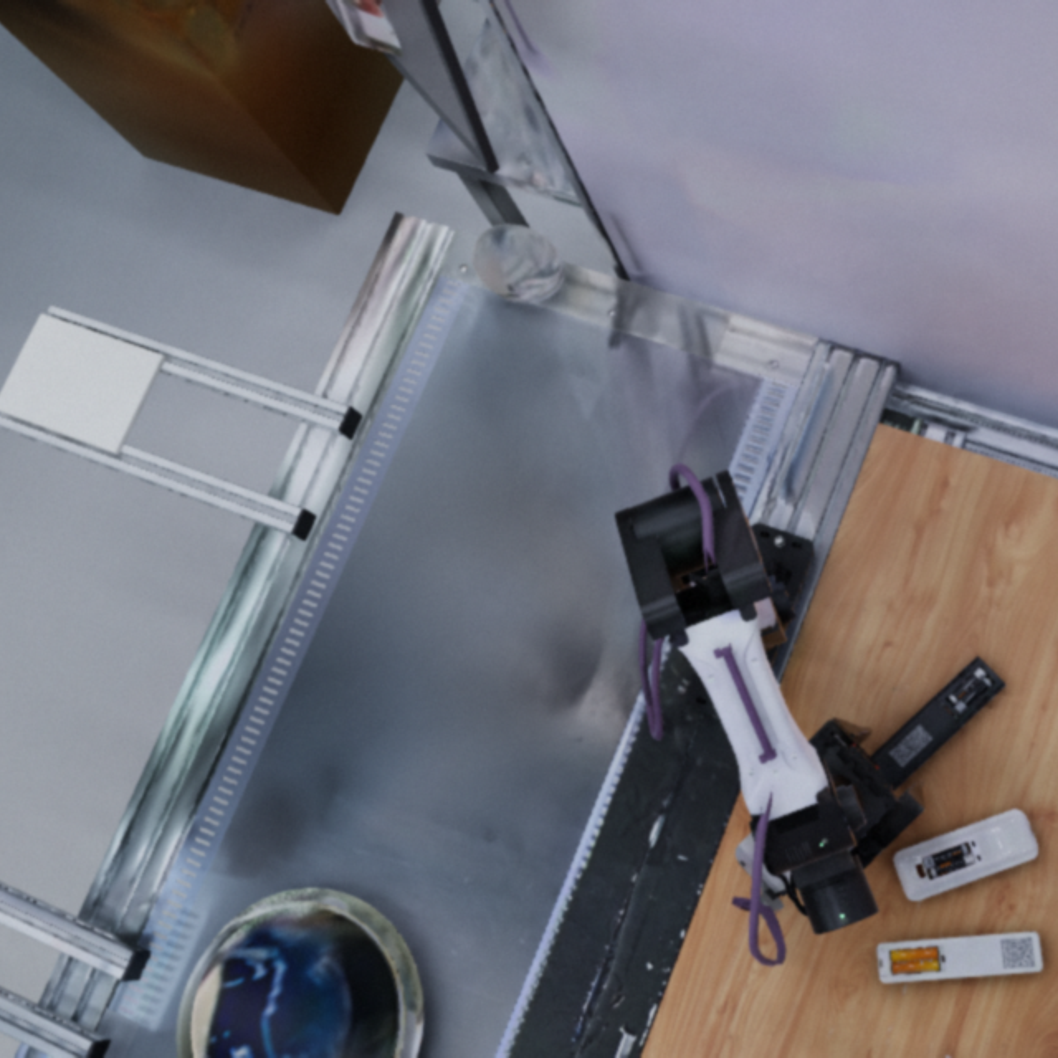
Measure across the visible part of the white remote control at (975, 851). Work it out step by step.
Actual size ~ 13.2 cm
Edge pixels: (899, 879), (1031, 831)
Size in pixels = sqrt((1031 - 899)**2 + (879 - 831)**2) = 140 px
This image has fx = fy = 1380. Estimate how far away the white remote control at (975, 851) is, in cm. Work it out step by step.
Distance from the camera = focal length * actual size / size in pixels = 1380 * 13.2 / 140 = 130.1 cm
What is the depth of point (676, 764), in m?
1.376
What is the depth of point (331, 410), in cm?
151.4
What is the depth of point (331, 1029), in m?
1.310
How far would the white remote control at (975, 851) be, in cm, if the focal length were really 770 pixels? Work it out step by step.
Distance from the camera = focal length * actual size / size in pixels = 770 * 13.2 / 140 = 72.6 cm
